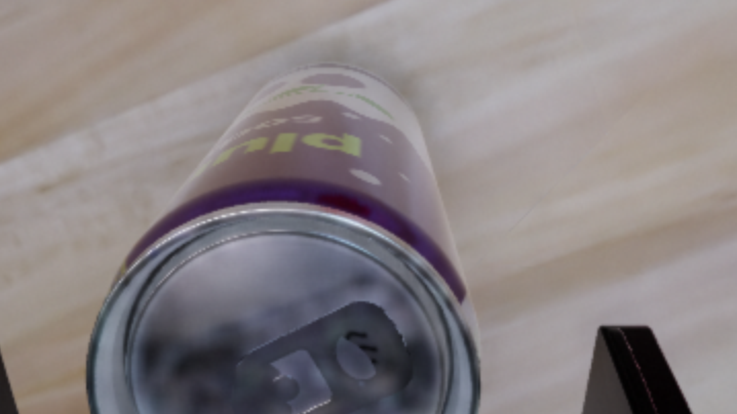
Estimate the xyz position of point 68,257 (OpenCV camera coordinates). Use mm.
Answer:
(-89, 15, 242)

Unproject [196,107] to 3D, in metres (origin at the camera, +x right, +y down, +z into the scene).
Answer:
(-0.048, -0.028, 0.229)

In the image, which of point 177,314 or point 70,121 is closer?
point 177,314

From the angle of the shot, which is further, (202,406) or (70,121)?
(70,121)

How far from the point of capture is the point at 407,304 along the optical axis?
0.10 metres

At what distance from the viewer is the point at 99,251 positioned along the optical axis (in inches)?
9.52

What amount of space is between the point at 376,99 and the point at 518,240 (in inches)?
3.16

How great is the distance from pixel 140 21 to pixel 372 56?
6.3cm

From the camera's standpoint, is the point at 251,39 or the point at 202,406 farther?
the point at 251,39

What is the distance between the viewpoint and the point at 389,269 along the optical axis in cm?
10.3

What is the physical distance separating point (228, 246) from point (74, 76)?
0.15m

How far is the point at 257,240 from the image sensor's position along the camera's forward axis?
102 millimetres

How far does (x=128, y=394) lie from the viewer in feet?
0.37

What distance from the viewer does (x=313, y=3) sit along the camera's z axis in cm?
22.1

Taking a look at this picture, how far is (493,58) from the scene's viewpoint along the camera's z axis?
225 millimetres

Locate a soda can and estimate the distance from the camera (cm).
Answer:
(280, 263), 10.2 cm

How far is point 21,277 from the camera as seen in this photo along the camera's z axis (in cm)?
24.4

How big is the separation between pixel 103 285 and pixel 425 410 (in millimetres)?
162
